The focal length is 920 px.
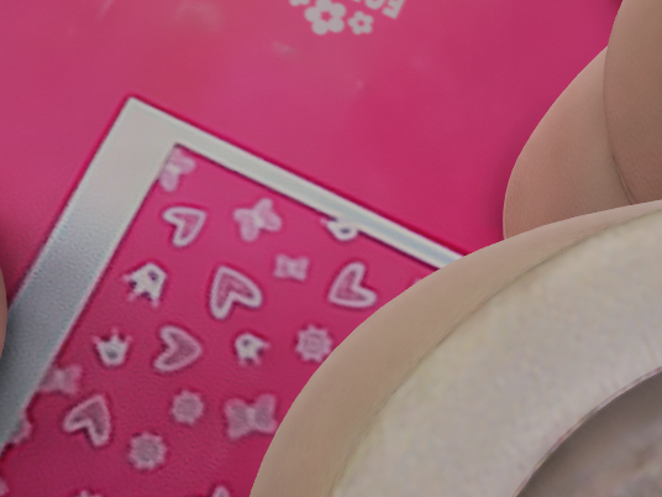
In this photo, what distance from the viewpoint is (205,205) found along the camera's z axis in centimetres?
41.3

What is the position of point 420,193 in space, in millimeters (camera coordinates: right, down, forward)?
(41, -25, 421)

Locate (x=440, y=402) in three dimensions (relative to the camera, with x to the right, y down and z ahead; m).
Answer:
(0.012, 0.016, 0.098)

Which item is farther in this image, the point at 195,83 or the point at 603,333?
the point at 195,83

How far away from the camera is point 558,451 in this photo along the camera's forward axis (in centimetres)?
11.5

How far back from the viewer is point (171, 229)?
1.344 ft

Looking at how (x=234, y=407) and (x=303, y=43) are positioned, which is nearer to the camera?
(x=234, y=407)

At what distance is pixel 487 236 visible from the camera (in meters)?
0.417

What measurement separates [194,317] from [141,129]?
90 mm

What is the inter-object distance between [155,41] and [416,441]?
1.199ft

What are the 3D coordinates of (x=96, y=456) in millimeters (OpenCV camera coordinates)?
(-97, 86, 383)

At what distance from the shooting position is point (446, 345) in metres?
0.100

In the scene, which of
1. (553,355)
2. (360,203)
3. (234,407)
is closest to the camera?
(553,355)

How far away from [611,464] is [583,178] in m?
0.208

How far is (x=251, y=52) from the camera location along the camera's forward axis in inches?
17.06

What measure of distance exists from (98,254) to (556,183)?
19.8 cm

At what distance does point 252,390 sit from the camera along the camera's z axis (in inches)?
15.52

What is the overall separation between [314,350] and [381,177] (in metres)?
0.085

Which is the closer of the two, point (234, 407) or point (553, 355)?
point (553, 355)

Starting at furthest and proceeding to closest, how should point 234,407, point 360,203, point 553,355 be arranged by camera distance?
point 360,203
point 234,407
point 553,355

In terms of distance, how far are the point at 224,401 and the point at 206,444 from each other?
1.9 centimetres

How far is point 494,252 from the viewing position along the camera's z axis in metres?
0.129

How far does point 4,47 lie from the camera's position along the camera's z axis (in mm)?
427
